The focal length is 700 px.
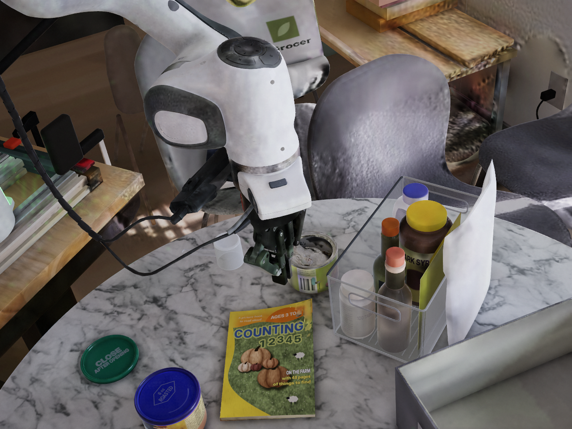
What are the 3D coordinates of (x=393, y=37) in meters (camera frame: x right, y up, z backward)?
(0.367, 0.607, -2.396)

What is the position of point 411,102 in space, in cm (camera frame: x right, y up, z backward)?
(29.2, 26.1, -162.5)

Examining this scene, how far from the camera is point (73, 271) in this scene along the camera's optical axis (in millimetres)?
1345

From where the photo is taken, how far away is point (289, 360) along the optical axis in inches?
39.36

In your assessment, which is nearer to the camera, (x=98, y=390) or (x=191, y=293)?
(x=98, y=390)

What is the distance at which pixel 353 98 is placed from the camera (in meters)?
1.52

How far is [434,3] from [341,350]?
1.77 meters

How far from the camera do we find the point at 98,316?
3.676ft

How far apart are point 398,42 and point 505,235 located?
1340 millimetres

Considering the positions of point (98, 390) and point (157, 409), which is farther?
point (98, 390)

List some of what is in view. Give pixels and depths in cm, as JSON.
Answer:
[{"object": "white sheet", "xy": [474, 233], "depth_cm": 88.8}, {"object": "book", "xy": [276, 348], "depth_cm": 102.0}]

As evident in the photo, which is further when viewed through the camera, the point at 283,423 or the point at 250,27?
the point at 250,27

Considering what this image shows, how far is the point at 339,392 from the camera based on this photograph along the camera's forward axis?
3.174ft

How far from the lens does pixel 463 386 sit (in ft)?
3.03

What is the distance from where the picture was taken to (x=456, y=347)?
86.8 centimetres

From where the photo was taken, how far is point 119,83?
2167 millimetres

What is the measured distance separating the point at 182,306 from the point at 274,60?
50.0 cm

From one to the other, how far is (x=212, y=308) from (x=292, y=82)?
48.11 inches
